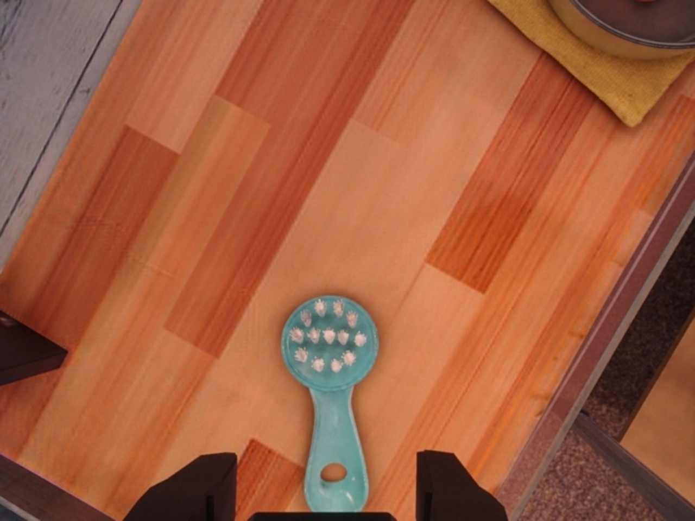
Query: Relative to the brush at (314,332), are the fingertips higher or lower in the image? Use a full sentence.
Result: The fingertips are lower in the image.
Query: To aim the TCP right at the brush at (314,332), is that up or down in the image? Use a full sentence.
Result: Per the wrist feed, pointing the jaws at the brush needs a move up.
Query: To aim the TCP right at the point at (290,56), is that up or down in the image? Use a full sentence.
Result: Per the wrist feed, pointing the jaws at the point at (290,56) needs a move up.
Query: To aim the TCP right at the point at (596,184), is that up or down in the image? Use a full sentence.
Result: Per the wrist feed, pointing the jaws at the point at (596,184) needs a move up.
